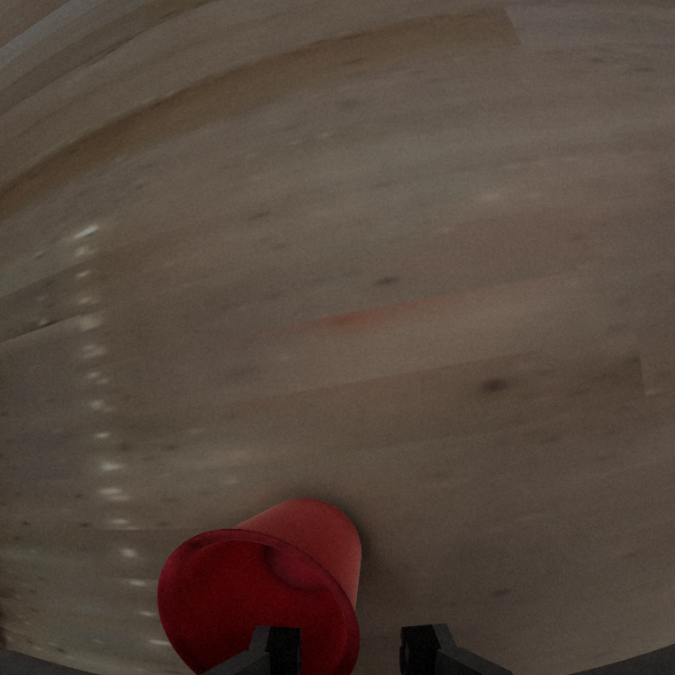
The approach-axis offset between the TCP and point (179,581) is 1.9 centimeters.
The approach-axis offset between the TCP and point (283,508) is 5.6 centimeters.
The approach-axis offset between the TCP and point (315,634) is 4.3 centimeters.
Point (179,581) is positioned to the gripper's left.
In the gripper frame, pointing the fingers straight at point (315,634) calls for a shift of 1.4 centimeters left and 2.6 centimeters down.
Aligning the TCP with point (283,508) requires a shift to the left.
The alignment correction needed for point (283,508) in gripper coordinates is 2.7 centimeters left and 3.0 centimeters up.
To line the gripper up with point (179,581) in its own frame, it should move 6.3 centimeters left and 1.1 centimeters up.
